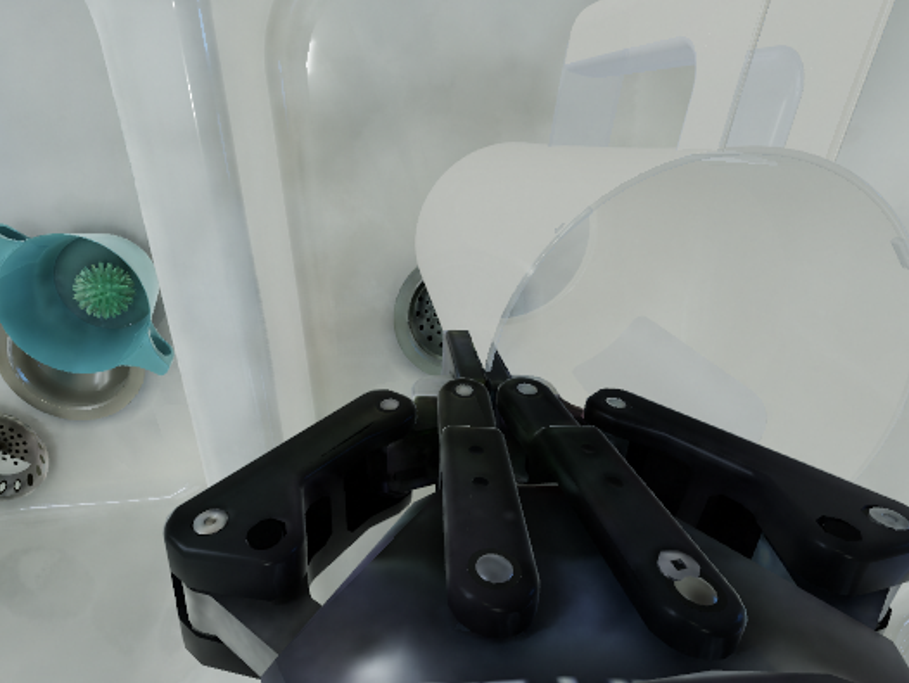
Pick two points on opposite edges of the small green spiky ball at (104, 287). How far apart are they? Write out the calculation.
Actual span ≈ 3.4 cm
Opposite edges: (104, 271), (104, 318)
Span in pixels = 318 - 271 = 47 px
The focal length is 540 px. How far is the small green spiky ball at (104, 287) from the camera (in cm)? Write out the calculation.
Distance from the camera = focal length × actual span / span in pixels = 540 × 3.4 / 47 = 39.1 cm
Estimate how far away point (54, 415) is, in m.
0.445
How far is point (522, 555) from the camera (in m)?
0.075
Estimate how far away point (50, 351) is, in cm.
36.9
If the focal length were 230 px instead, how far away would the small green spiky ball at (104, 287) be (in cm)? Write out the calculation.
Distance from the camera = focal length × actual span / span in pixels = 230 × 3.4 / 47 = 16.6 cm
